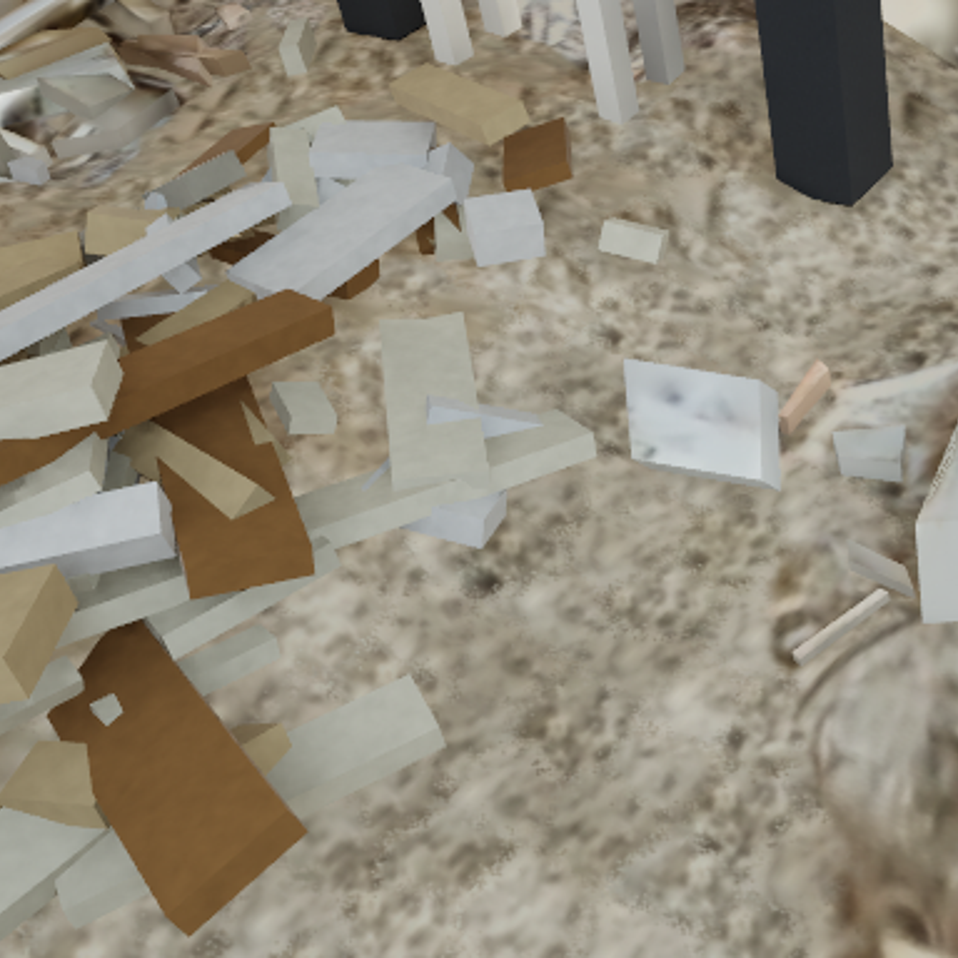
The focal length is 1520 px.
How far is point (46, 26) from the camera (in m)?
2.383
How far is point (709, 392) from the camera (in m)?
1.722
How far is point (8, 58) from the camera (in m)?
2.276
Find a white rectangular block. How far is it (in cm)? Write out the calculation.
Location: (702, 445)
Edges: (628, 412), (777, 436)
Size in the image = √((777 − 628)² + (436 − 412)²) = 151 px
Real size ≈ 17.1 cm
Distance = focal length × real size / size in the image = 1520 × 17.1 / 151 = 172.1 cm
